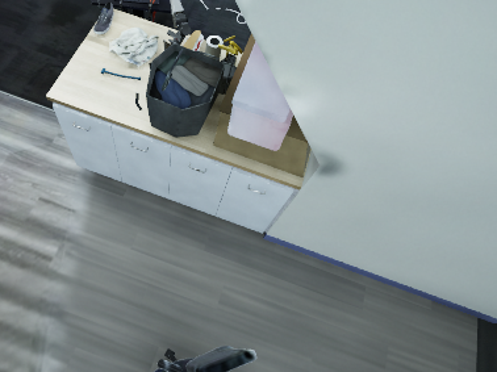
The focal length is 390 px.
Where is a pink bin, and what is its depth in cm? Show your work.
Pixel: (251, 129)
Edges: (230, 119), (287, 131)
Apparent size = √((287 − 230)² + (131 − 119)²) = 58 px
Actual size ≈ 25.8 cm
Depth = focal length × actual size ÷ apparent size = 390 × 25.8 ÷ 58 = 173.5 cm
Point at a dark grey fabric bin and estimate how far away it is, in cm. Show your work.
Pixel: (176, 87)
Edges: (166, 132), (192, 50)
Apparent size = √((192 − 166)² + (132 − 50)²) = 86 px
Actual size ≈ 46.9 cm
Depth = focal length × actual size ÷ apparent size = 390 × 46.9 ÷ 86 = 212.7 cm
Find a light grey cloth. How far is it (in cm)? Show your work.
Pixel: (136, 40)
Edges: (118, 37), (154, 54)
Apparent size = √((154 − 118)² + (54 − 37)²) = 40 px
Actual size ≈ 25.8 cm
Depth = focal length × actual size ÷ apparent size = 390 × 25.8 ÷ 40 = 251.6 cm
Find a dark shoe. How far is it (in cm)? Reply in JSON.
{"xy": [105, 12], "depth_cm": 248.3}
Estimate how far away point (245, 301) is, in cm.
274.4
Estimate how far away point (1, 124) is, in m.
3.13
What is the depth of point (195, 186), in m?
2.57
